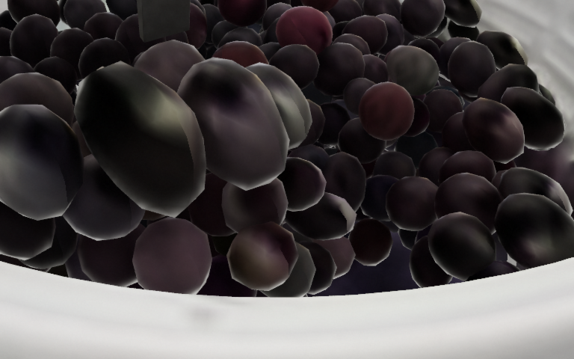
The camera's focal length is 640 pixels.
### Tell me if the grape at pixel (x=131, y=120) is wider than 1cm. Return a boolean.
true

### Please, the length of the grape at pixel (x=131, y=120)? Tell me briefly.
The maximum extent of the grape at pixel (x=131, y=120) is roughly 3.8cm.

